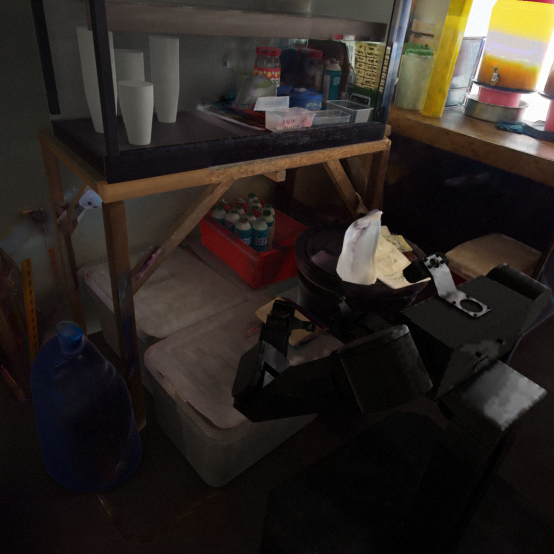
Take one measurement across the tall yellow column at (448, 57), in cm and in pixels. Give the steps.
True size ≈ 9.3 cm
Endpoints: (436, 54), (457, 60)
Apparent size = √((457 − 436)² + (60 − 54)²) = 22 px
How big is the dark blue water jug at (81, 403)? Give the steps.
True size ≈ 51.6 cm
Endpoints: (62, 320), (101, 490)
Apparent size = √((101 − 62)² + (490 − 320)²) = 174 px
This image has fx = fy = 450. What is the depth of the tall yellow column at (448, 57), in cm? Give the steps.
Distance = focal length × true size / apparent size = 450 × 9.3 / 22 = 190.2 cm
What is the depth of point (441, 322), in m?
0.754
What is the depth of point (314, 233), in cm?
173.2
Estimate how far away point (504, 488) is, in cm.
117.4
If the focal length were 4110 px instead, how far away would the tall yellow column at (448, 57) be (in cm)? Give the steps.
Distance = focal length × true size / apparent size = 4110 × 9.3 / 22 = 1737.4 cm
